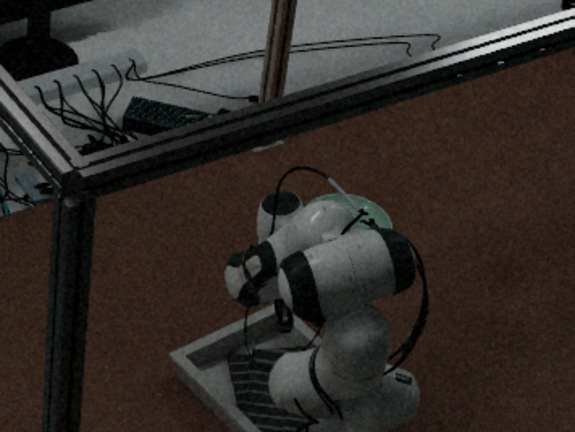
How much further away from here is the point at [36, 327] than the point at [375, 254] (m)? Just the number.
0.82
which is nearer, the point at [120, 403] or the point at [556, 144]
point at [120, 403]
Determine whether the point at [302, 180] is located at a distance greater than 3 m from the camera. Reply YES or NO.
YES.
